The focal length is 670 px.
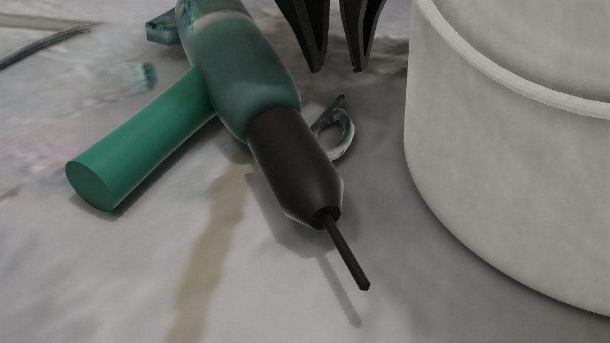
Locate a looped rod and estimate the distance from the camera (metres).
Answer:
(339,114), 0.454 metres

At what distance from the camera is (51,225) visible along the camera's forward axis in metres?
0.394

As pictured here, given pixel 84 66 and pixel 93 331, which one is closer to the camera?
pixel 93 331

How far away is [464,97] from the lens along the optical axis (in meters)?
0.321

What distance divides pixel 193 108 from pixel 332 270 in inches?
5.62

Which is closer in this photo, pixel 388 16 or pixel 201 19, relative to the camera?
pixel 201 19

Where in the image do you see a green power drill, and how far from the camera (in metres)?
(224,78), 0.419 metres

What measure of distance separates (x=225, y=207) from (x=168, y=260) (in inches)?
1.96

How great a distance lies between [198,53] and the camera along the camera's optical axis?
17.69 inches

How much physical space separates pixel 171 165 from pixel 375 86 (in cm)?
16.3

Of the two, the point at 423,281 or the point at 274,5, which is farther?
the point at 274,5

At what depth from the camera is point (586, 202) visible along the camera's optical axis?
29.9cm

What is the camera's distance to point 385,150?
441mm

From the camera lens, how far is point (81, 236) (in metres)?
0.388

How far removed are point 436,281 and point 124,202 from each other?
0.192 meters

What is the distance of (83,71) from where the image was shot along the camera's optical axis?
50.9cm

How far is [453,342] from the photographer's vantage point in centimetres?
33.5

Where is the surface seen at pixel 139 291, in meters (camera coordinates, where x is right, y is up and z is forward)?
(-0.090, -0.065, 0.360)

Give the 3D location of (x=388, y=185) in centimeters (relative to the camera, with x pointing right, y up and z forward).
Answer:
(5.2, -0.9, 41.7)

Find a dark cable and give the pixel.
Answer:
(83, 27)
